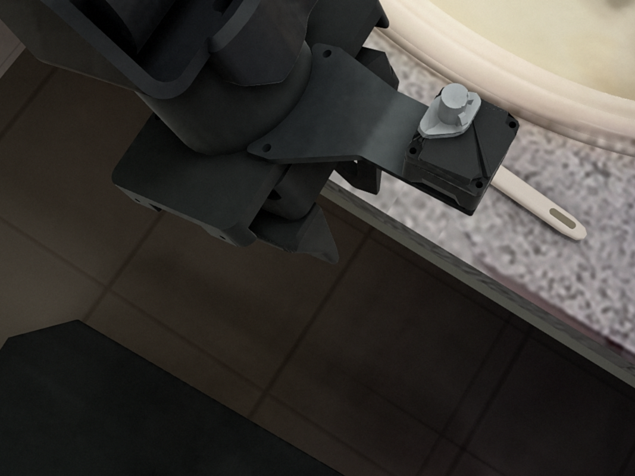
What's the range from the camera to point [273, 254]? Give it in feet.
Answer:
4.3
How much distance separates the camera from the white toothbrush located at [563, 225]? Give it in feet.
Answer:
1.6
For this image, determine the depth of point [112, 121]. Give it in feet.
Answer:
4.4
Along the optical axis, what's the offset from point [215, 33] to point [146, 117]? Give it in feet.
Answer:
3.7
